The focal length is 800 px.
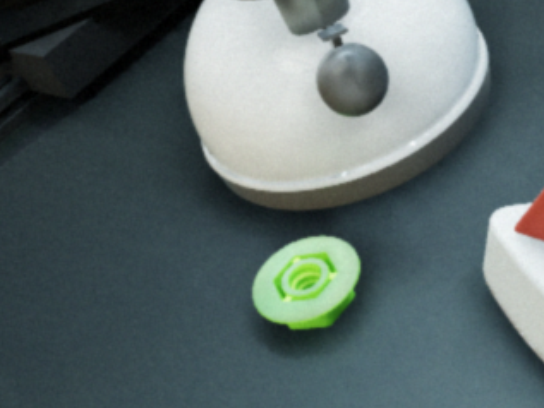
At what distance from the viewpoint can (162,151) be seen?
37.1 centimetres

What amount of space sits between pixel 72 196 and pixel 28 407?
4.67 inches

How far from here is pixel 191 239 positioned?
1.031 feet

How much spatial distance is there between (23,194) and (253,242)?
0.479 ft

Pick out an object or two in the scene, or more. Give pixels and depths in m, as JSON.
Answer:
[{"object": "green toy", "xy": [294, 294], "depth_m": 0.251}]

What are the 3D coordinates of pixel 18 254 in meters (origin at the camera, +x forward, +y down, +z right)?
(0.353, 0.022, -0.110)

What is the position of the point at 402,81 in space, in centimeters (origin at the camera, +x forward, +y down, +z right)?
(27.0, -4.2, 4.4)

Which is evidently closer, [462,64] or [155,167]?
[462,64]

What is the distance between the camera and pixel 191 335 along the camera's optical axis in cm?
27.4

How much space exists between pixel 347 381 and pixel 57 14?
28.5cm

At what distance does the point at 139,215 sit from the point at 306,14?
0.12 metres

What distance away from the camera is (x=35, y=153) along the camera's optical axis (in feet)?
1.37

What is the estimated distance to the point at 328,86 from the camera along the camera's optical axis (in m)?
0.24

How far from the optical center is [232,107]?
28.4 cm

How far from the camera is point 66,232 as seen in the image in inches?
13.85

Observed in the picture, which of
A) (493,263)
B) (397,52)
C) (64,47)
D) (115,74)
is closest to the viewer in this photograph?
(493,263)

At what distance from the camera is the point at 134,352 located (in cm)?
27.9

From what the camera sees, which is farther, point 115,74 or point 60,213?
point 115,74
